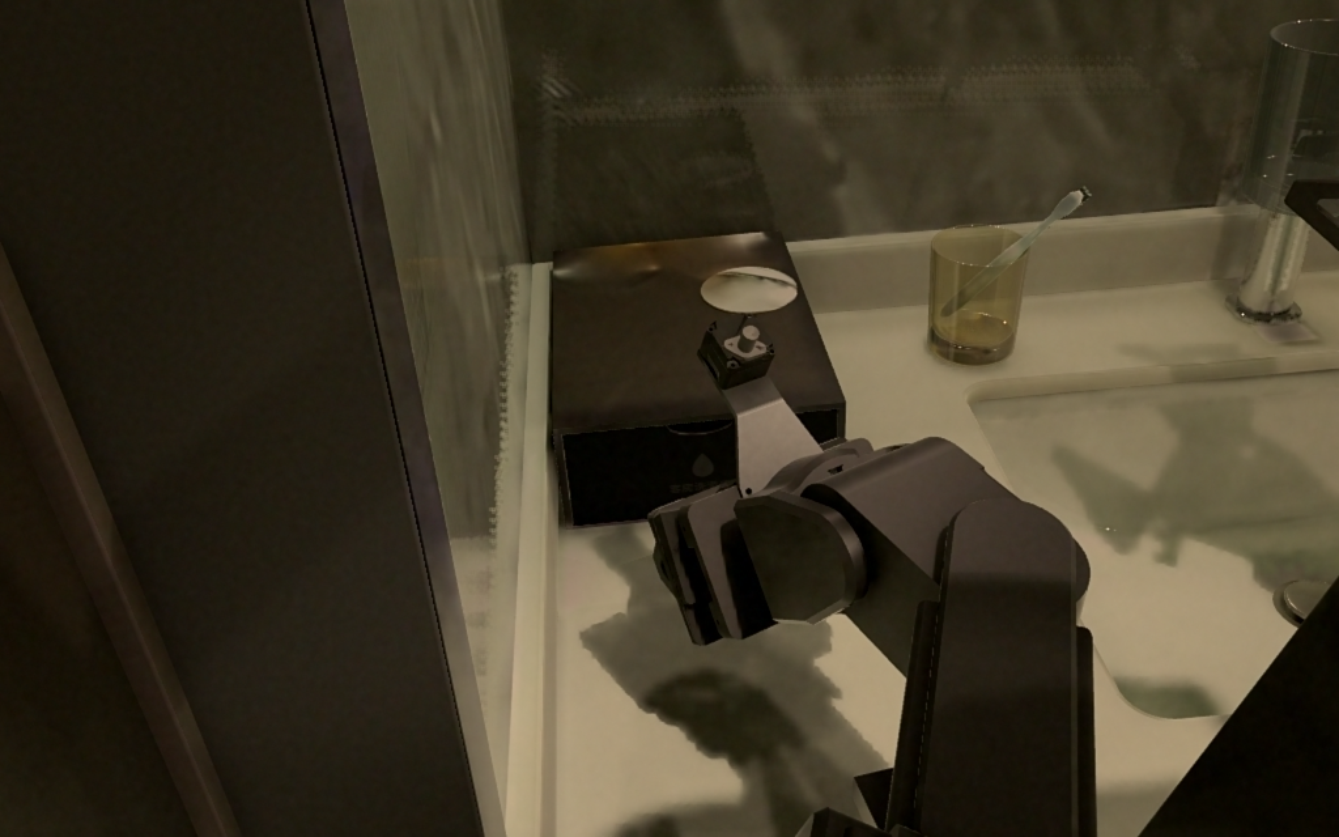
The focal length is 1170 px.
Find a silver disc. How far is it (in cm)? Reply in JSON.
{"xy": [757, 280], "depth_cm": 85.5}
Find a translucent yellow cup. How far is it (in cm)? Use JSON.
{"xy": [959, 284], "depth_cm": 85.2}
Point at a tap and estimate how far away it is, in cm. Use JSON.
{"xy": [1270, 280], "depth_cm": 90.6}
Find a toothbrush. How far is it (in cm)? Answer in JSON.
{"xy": [1070, 203], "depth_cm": 78.9}
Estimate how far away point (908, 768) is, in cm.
34.1
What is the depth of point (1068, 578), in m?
0.388
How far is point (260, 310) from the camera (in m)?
0.280
